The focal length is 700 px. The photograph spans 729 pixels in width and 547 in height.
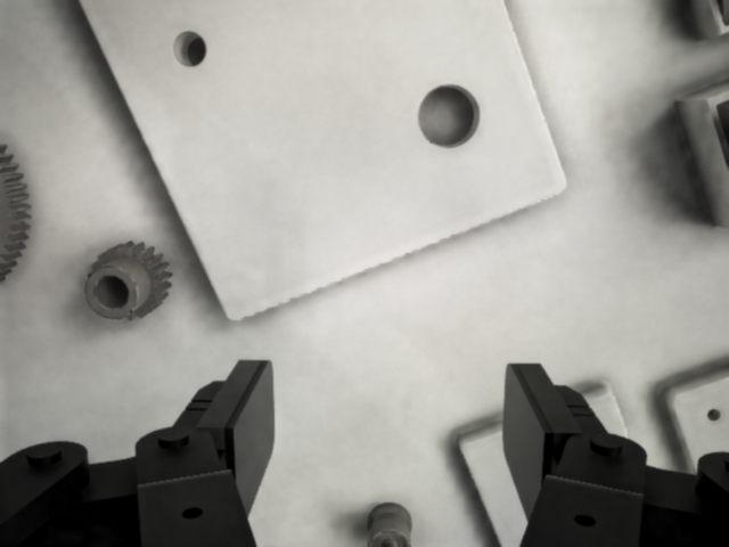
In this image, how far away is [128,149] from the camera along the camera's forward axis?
210mm

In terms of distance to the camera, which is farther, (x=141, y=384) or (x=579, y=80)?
(x=141, y=384)

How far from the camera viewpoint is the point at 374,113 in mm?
192

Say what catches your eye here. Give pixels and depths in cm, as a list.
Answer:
- small grey gear (120, 270): 19.7 cm

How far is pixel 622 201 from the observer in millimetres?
208

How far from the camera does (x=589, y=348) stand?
8.60 inches

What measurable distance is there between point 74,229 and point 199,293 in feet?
0.141

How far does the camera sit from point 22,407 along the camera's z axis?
0.757 feet

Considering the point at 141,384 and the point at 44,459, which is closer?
the point at 44,459

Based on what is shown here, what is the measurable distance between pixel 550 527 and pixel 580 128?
0.148 metres

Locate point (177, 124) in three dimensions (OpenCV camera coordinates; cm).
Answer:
(-5.2, -4.1, 19.5)

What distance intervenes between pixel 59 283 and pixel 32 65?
0.216 ft

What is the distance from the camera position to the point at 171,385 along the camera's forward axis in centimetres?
22.7

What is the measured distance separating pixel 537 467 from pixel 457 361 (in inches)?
3.87

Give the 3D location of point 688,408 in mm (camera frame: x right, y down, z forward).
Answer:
(99, 41, 213)

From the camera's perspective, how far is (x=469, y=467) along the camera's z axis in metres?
0.220

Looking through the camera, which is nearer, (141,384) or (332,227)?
(332,227)

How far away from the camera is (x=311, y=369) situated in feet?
0.734
